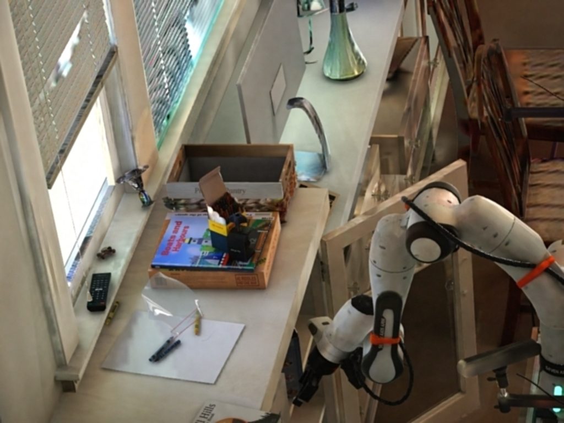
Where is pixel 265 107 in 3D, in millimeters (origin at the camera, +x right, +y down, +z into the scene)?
(-46, -285, 5053)

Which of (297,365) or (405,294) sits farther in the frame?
(297,365)

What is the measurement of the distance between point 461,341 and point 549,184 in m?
0.73

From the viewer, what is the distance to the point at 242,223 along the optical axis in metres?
4.47

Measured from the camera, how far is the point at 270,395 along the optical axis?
4.18 metres

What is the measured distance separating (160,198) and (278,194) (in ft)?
1.23

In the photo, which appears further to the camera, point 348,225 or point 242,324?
point 348,225

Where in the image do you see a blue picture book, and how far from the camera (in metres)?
(178,244), 4.523 metres

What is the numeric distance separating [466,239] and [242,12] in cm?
191.7

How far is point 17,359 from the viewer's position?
3916 millimetres

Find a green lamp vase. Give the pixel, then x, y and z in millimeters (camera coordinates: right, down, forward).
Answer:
(337, 67), at (167, -434, 5577)

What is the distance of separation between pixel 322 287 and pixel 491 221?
885mm

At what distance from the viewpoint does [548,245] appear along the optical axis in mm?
5610

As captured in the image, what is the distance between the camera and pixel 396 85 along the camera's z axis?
19.829 ft

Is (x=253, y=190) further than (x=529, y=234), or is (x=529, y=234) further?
(x=253, y=190)

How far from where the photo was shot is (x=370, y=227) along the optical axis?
484.9cm

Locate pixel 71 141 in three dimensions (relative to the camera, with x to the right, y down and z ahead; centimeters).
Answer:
(-47.4, -15.8, 417.0)

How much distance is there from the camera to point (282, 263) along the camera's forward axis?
4.52 m

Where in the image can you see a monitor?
[261,90]

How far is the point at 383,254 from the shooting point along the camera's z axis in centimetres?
420.5
